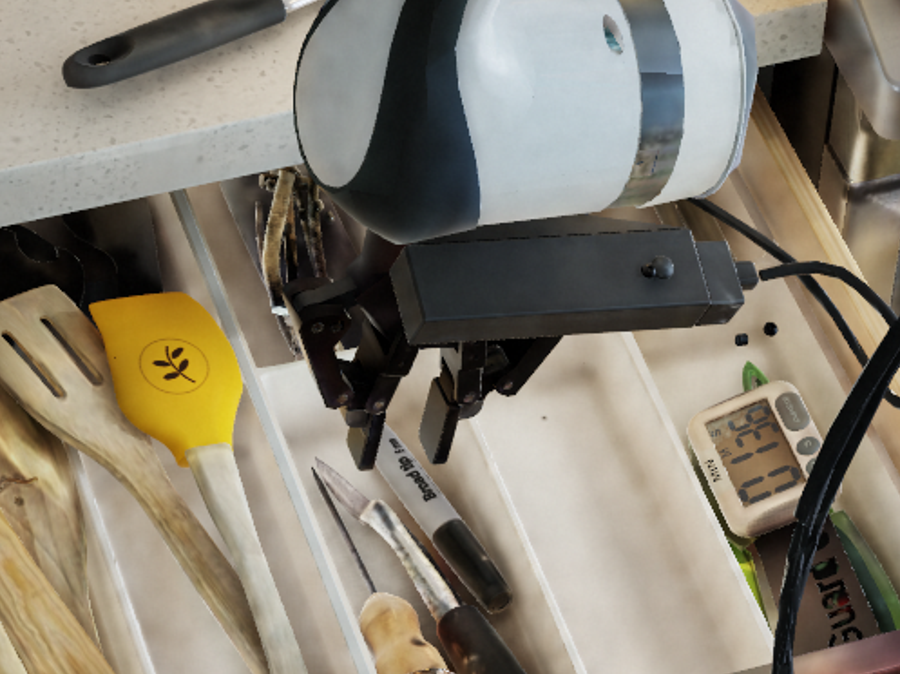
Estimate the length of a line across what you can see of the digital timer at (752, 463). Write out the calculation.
Physical size ≈ 6.0 cm
Edge pixels: (708, 483), (818, 434)
Size in pixels = √((818 - 708)² + (483 - 434)²) = 120 px
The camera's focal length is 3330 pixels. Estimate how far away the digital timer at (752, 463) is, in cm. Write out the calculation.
Distance = focal length · physical size / size in pixels = 3330 · 6.0 / 120 = 166.5 cm
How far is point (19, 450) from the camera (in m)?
1.602
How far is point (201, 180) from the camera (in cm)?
161.5
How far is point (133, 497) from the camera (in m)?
1.648
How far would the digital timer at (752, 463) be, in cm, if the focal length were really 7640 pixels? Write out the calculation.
Distance = focal length · physical size / size in pixels = 7640 · 6.0 / 120 = 382.0 cm
